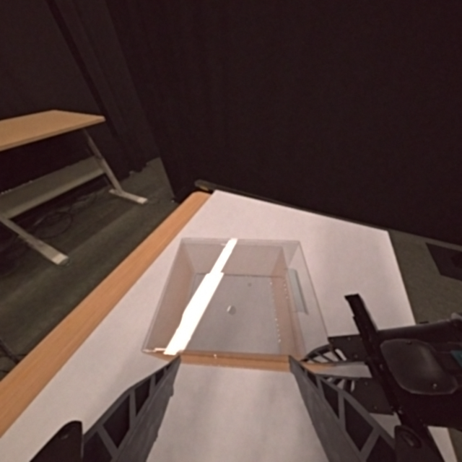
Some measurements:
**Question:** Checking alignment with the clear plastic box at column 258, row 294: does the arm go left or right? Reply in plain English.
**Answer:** Easy: right.

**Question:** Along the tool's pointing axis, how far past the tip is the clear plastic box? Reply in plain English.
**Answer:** Around 7.7 centimeters forward.

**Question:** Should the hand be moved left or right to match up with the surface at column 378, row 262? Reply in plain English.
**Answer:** From what I can see, right.

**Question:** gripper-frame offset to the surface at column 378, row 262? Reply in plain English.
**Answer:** Go 32.7 centimeters right, 4.2 centimeters up and 23.8 centimeters forward.

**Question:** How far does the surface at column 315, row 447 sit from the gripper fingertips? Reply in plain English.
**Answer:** About 19.7 centimeters straight-line.

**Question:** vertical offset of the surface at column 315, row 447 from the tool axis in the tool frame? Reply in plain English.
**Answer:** The gripper's vertical error to the surface at column 315, row 447, expressed in its own frame, is 15.3 centimeters down.

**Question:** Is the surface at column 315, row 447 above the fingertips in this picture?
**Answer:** No.

